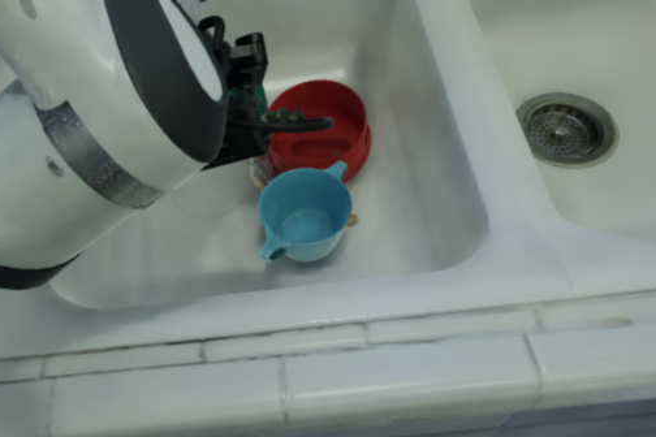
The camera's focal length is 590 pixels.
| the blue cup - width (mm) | 96 |
